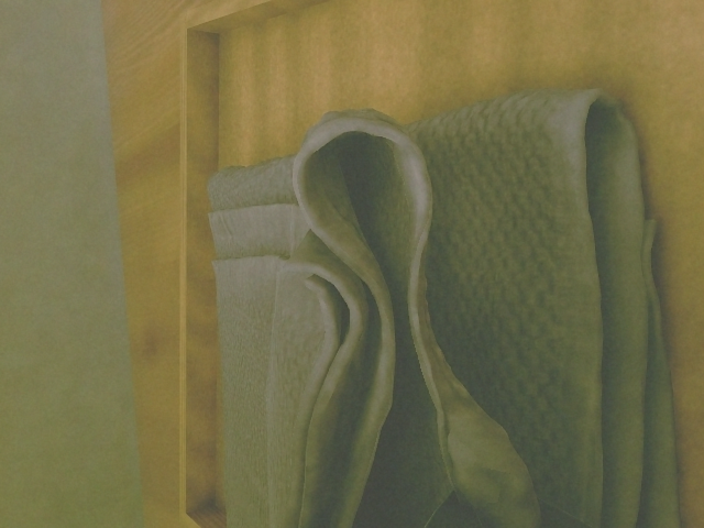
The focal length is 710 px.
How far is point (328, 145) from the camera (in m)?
0.16
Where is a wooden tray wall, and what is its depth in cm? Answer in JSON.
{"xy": [200, 102], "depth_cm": 34.7}
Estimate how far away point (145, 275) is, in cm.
46.6
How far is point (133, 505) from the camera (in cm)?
53.7
